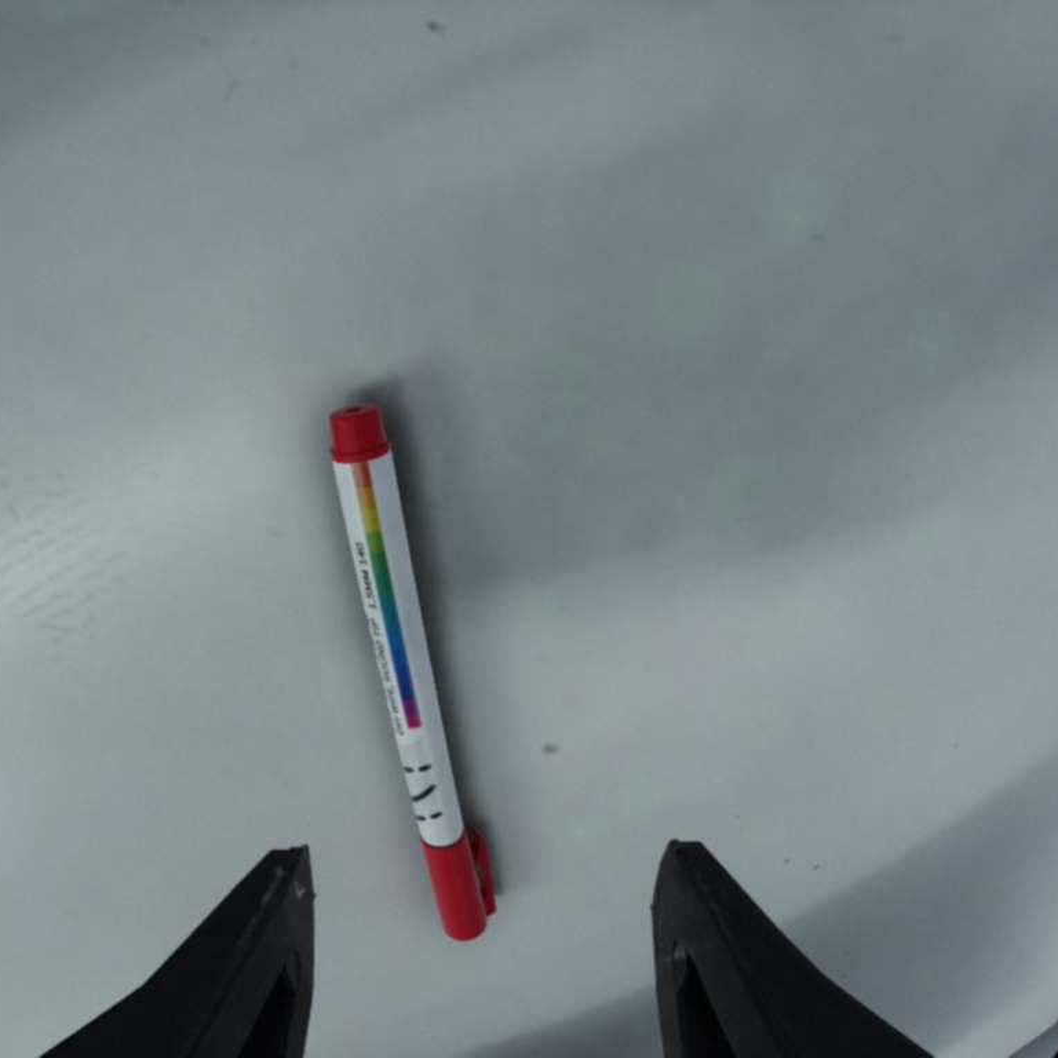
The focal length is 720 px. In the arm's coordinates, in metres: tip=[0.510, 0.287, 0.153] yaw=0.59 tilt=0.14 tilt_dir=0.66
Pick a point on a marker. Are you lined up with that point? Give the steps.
Marker: pixel (452, 891)
Where the gripper would land: (441, 660)
Gap right in the image ~ -0.001 m
Gap up in the image ~ -0.062 m
Image right, in the arm's axes = (cos(yaw), sin(yaw)) = (cos(0.59), sin(0.59)) = (0.831, 0.556)
Image up, in the arm's axes = (-sin(yaw), cos(yaw)) = (-0.556, 0.831)
Move = gap right * image right + gap up * image up = -0.001 * (0.831, 0.556) + (-0.062) * (-0.556, 0.831) = (0.034, -0.052) m
Goal = tip + move = (0.510, 0.287) + (0.034, -0.052) = (0.544, 0.235) m
Length of the move = sqrt(0.034**2 + (-0.052)**2) = 0.062 m
Lined up (within 0.02 m)? 0.062 >= 0.02, so no
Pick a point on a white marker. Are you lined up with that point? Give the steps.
White marker: pixel (371, 455)
Where the gripper would land: (441, 660)
Gap right in the image ~ -0.012 m
Gap up in the image ~ 0.047 m
Image right, in the arm's axes = (cos(yaw), sin(yaw)) = (cos(0.59), sin(0.59)) = (0.831, 0.556)
Image up, in the arm's axes = (-sin(yaw), cos(yaw)) = (-0.556, 0.831)
Move = gap right * image right + gap up * image up = -0.012 * (0.831, 0.556) + 0.047 * (-0.556, 0.831) = (-0.036, 0.032) m
Goal = tip + move = (0.510, 0.287) + (-0.036, 0.032) = (0.474, 0.319) m
Length of the move = sqrt((-0.036)**2 + 0.032**2) = 0.048 m
Lined up (within 0.02 m)? 0.048 >= 0.02, so no
